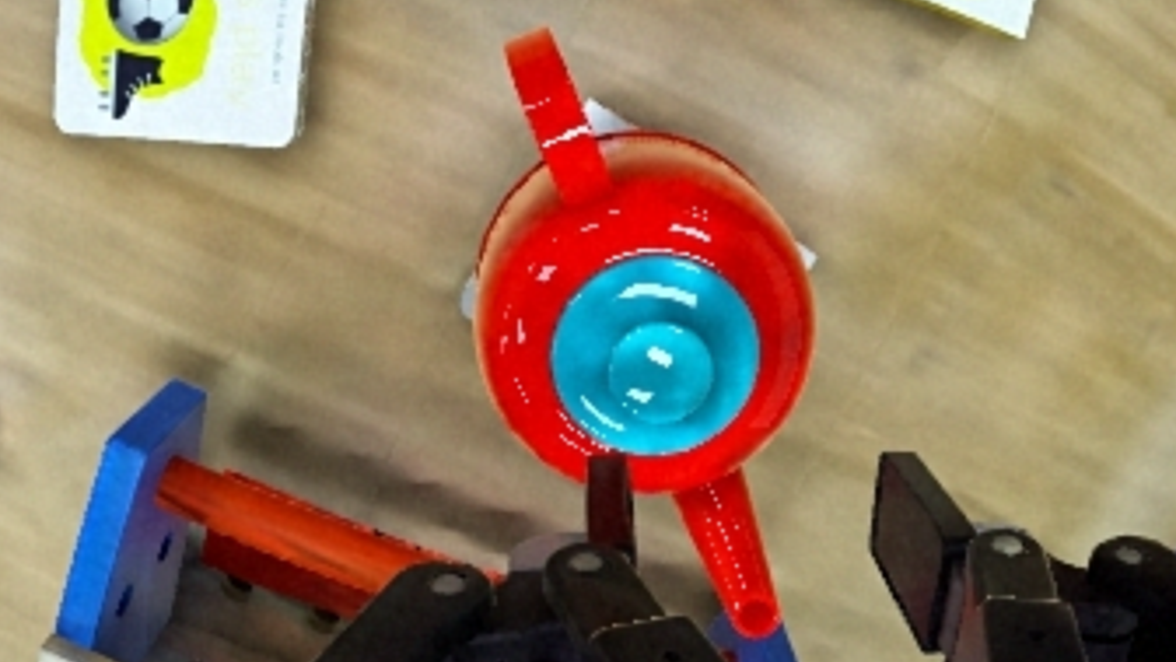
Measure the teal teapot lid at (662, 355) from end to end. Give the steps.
Physical size ≈ 5.5 cm
Edges: (553, 355), (759, 355)
Size in pixels = 759 − 553 = 206 px
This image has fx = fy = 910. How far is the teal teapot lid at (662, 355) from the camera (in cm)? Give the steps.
Depth = focal length × physical size ÷ size in pixels = 910 × 5.5 ÷ 206 = 24.3 cm
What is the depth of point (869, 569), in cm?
37.8
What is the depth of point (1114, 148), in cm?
32.6
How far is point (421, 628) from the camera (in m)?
0.10
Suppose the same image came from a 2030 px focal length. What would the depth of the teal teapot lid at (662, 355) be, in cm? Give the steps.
Depth = focal length × physical size ÷ size in pixels = 2030 × 5.5 ÷ 206 = 54.2 cm
